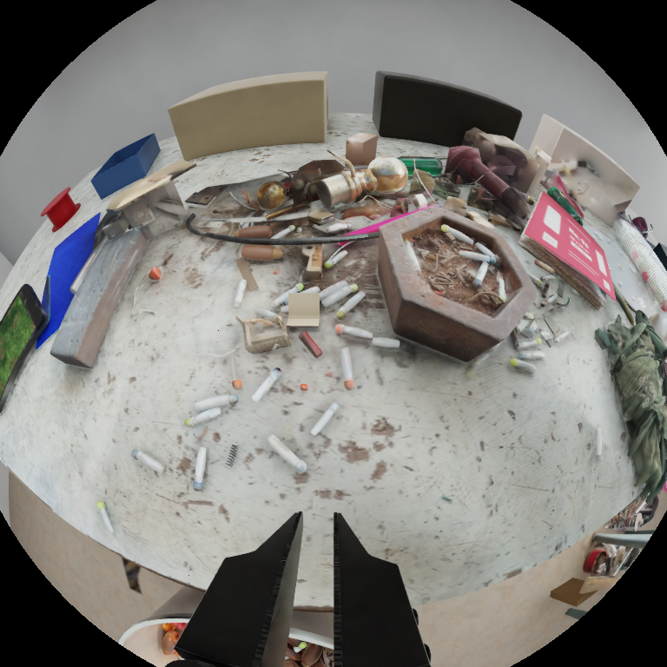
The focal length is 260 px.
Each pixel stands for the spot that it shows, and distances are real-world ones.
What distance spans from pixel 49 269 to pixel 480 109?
2.474 ft

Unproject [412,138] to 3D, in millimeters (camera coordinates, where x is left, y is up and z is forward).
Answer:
(-137, 337, 347)

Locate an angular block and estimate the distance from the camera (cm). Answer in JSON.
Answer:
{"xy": [151, 205], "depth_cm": 20.0}

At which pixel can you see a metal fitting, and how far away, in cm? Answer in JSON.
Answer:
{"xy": [333, 197], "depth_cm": 21.5}

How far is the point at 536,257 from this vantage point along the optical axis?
21.9cm

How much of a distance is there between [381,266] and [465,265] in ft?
0.20

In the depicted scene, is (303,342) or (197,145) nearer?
(303,342)

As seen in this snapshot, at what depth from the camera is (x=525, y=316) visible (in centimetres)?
17.7

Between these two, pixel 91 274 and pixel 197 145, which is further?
pixel 197 145

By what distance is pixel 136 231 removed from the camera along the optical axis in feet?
0.67

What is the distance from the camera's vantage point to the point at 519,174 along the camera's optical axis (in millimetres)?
273

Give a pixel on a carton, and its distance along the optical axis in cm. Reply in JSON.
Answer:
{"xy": [299, 112], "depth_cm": 28.5}

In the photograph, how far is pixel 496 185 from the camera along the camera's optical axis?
0.24 metres

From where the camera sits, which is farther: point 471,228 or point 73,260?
point 73,260

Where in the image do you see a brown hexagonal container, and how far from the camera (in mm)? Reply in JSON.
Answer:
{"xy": [435, 320], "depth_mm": 137}

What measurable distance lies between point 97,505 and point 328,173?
13.87 inches

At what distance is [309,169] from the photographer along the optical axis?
0.23 metres

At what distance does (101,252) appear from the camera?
0.19 metres

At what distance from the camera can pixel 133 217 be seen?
190mm

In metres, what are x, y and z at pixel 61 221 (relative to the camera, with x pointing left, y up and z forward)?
(0.565, 0.233, 0.286)

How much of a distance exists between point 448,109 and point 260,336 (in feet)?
1.50
